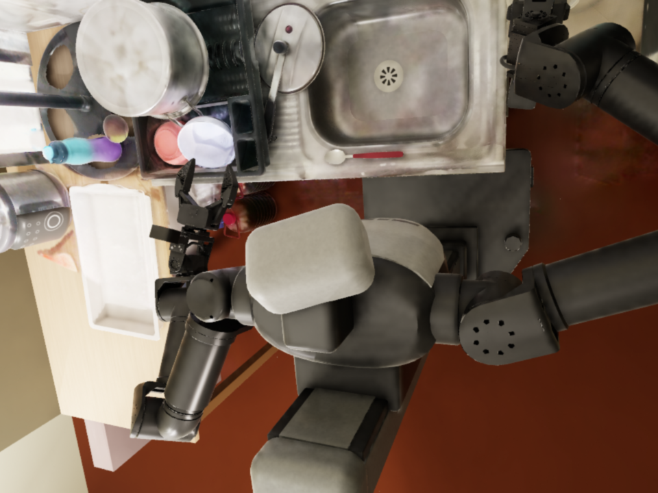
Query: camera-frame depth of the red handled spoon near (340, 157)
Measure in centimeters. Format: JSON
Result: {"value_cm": 118}
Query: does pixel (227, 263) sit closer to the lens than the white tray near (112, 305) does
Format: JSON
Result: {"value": false}
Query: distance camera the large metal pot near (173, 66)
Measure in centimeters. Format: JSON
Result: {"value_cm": 106}
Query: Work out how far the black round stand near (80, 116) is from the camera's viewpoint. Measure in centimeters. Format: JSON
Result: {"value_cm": 148}
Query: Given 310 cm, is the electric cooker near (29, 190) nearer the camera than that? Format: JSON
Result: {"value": true}
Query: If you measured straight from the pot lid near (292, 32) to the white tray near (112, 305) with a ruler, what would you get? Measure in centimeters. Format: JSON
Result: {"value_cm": 113}
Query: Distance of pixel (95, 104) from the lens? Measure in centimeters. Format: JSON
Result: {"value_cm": 144}
